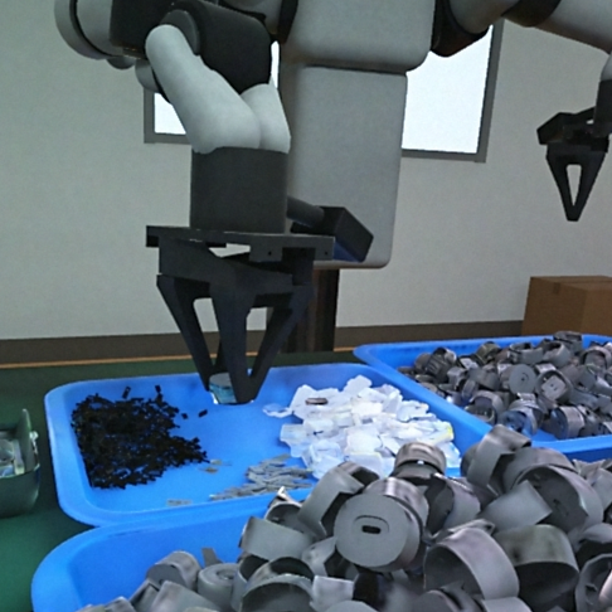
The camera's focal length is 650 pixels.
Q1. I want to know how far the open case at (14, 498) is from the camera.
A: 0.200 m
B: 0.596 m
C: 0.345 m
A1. C

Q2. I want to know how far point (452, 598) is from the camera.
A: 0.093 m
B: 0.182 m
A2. B

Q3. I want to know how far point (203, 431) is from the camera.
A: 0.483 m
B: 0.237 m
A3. A

